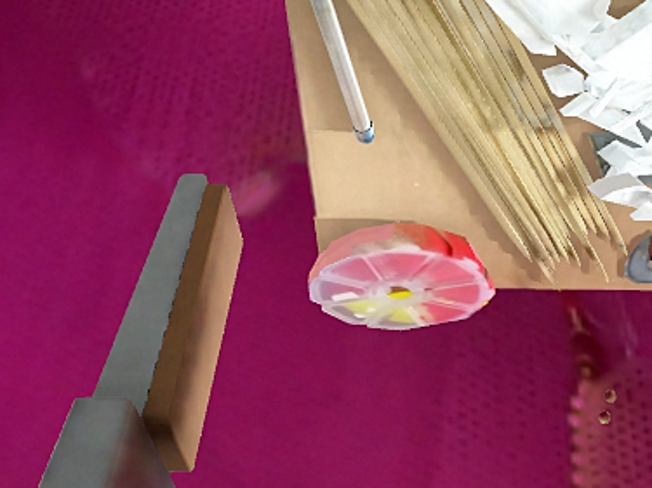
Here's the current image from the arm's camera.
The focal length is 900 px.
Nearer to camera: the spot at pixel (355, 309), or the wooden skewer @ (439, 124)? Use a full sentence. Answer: For the spot at pixel (355, 309) versus the wooden skewer @ (439, 124), closer to the camera is the wooden skewer @ (439, 124).
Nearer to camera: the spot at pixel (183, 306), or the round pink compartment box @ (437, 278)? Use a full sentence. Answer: For the spot at pixel (183, 306) versus the round pink compartment box @ (437, 278), closer to the camera is the spot at pixel (183, 306).
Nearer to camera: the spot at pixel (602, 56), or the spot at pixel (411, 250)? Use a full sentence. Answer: For the spot at pixel (602, 56) versus the spot at pixel (411, 250), closer to the camera is the spot at pixel (602, 56).
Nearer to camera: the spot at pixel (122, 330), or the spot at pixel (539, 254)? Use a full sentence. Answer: For the spot at pixel (122, 330) versus the spot at pixel (539, 254), closer to the camera is the spot at pixel (122, 330).
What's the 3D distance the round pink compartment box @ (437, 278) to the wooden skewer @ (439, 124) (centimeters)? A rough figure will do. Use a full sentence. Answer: The wooden skewer @ (439, 124) lies at a distance from the round pink compartment box @ (437, 278) of about 13 cm.
